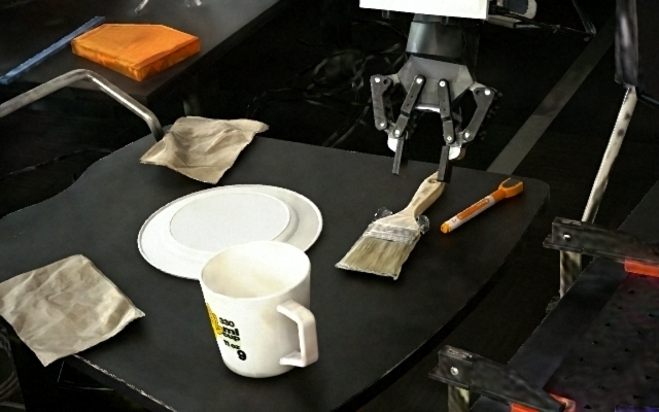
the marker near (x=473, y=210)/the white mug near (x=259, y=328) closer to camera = white mug
